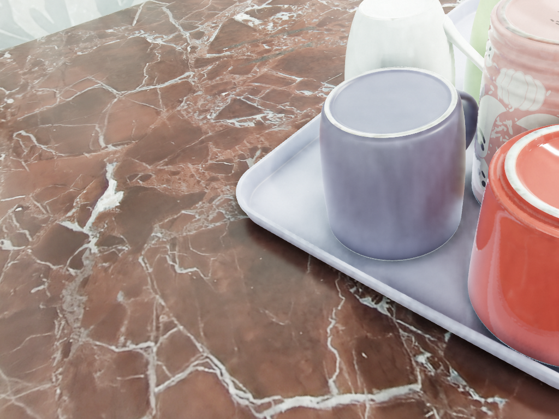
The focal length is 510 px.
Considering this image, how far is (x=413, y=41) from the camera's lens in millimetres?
326

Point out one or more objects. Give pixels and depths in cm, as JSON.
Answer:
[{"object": "purple grey mug", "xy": [377, 167], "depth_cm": 26.9}]

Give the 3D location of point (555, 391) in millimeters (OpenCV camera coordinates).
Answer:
(130, 86, 242)

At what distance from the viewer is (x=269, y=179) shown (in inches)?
15.44

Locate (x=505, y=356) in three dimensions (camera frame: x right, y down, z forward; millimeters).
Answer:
(109, 71, 249)

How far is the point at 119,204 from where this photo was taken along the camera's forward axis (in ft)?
1.334

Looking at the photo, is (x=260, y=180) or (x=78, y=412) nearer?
(x=78, y=412)

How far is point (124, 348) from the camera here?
0.303 meters

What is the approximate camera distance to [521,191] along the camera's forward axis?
0.710 ft

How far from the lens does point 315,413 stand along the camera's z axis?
0.836 ft

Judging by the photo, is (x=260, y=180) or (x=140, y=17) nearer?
(x=260, y=180)

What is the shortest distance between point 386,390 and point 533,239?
0.104 meters

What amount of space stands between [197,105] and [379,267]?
0.272 m

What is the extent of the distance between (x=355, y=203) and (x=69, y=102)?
1.284 ft

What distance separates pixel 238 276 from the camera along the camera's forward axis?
0.329 metres

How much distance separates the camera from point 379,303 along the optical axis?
29.6 centimetres

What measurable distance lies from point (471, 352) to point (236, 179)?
0.216 metres

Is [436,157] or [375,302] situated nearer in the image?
[436,157]
